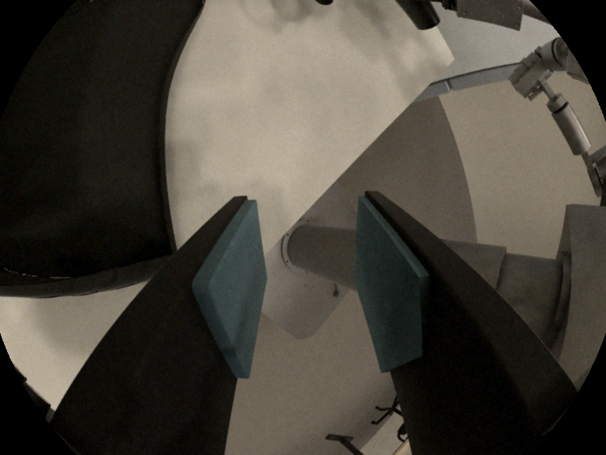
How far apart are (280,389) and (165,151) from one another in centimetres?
162.4

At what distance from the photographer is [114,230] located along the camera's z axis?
107mm

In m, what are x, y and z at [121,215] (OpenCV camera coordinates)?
(-0.117, -0.008, 0.109)

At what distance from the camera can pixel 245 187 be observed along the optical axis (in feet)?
0.513

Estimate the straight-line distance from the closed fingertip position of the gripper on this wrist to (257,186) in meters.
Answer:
0.105

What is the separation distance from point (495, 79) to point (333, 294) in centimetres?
112.0

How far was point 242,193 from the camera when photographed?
0.156 meters

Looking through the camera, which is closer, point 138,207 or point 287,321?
point 138,207

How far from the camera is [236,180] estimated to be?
0.499 ft

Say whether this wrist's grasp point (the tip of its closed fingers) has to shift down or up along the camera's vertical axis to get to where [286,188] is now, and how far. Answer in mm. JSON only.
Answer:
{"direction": "up", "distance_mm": 35}

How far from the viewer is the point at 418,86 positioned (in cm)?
28.9

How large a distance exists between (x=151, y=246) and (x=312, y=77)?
0.199 m

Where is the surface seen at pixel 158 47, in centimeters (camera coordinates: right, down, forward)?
(-11.1, -13.8, 10.2)

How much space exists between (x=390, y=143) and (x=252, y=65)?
1770mm

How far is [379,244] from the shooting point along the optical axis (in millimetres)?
45

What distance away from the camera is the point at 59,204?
81mm

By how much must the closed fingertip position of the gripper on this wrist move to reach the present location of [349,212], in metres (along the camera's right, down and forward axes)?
(0.187, -0.063, 0.806)

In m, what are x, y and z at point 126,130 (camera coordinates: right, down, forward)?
(-0.118, -0.064, 0.104)

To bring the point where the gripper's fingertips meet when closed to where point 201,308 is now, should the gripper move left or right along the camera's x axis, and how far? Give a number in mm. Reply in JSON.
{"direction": "left", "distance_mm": 17}

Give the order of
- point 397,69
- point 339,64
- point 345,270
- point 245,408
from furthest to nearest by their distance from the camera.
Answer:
point 245,408, point 345,270, point 397,69, point 339,64

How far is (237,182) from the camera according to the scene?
15.3 cm

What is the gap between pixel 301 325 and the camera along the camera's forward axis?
787 mm

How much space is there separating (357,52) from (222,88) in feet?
0.605

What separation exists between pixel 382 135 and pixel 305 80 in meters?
1.655

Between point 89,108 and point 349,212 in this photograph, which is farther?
point 349,212

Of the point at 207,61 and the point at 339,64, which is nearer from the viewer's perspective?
the point at 207,61

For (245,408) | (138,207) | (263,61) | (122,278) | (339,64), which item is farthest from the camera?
(245,408)
